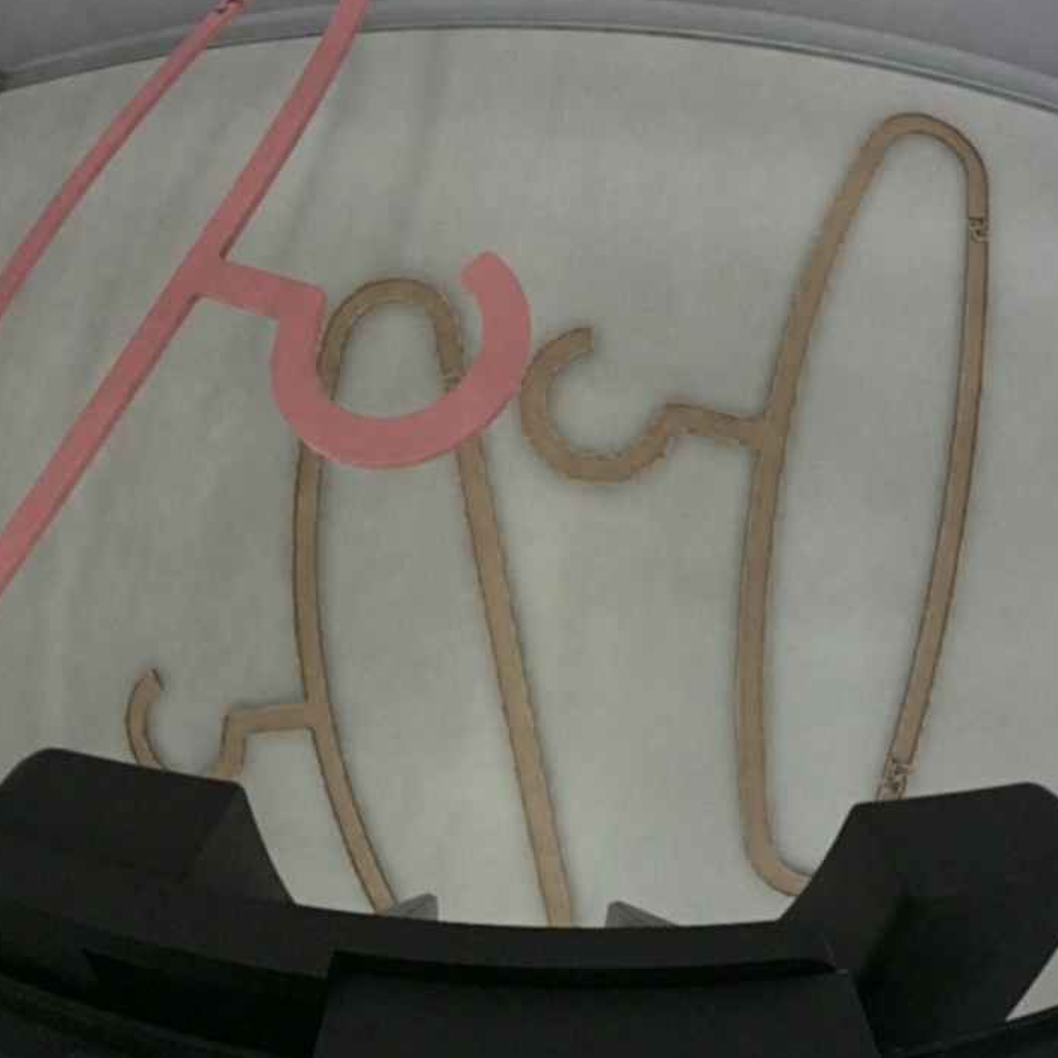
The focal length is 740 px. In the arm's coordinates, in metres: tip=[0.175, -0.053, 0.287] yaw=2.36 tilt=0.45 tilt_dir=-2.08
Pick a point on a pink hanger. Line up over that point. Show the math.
Pink hanger: at (377, 440)
Where the gripper would land: (577, 738)
Error right in the image ≈ -0.050 m
Error up in the image ≈ 0.108 m
Image right, in the arm's axes = (cos(yaw), sin(yaw)) = (cos(2.36), sin(2.36)) = (-0.710, 0.704)
Image up, in the arm's axes = (-sin(yaw), cos(yaw)) = (-0.704, -0.710)
Move = error right × image right + error up × image up = -0.050 × (-0.710, 0.704) + 0.108 × (-0.704, -0.710) = (-0.041, -0.112) m
Target = tip + move = (0.175, -0.053) + (-0.041, -0.112) = (0.134, -0.165) m
Length of the move = √((-0.041)² + (-0.112)²) = 0.119 m
Lined up already (within 0.02 m)? 0.119 ≥ 0.02, so no
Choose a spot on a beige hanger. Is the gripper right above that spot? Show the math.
Beige hanger: at (321, 712)
Where the gripper would land: (577, 738)
Error right in the image ≈ -0.127 m
Error up in the image ≈ 0.002 m
Image right, in the arm's axes = (cos(yaw), sin(yaw)) = (cos(2.36), sin(2.36)) = (-0.710, 0.704)
Image up, in the arm's axes = (-sin(yaw), cos(yaw)) = (-0.704, -0.710)
Move = error right × image right + error up × image up = -0.127 × (-0.710, 0.704) + 0.002 × (-0.704, -0.710) = (0.089, -0.091) m
Target = tip + move = (0.175, -0.053) + (0.089, -0.091) = (0.264, -0.144) m
Length of the move = √(0.089² + (-0.091)²) = 0.127 m
Lined up (within 0.02 m)? 0.127 ≥ 0.02, so no
